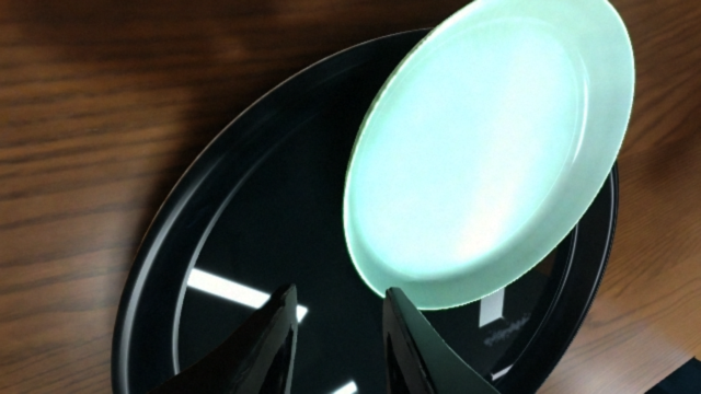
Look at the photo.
I need to know which of pixel [136, 129] and pixel [228, 285] is farther from the camera. Answer: That would be pixel [228, 285].
Distance of pixel [165, 190] from camera < 10 inches? (yes/no) Answer: Yes.
Tell me the distance between pixel [228, 285] and pixel [165, 190]. Measure in inches. Answer: roughly 2.3 inches
Find the distance between pixel [104, 4] and the camera. Measure in inches. Answer: 4.4 inches or so.
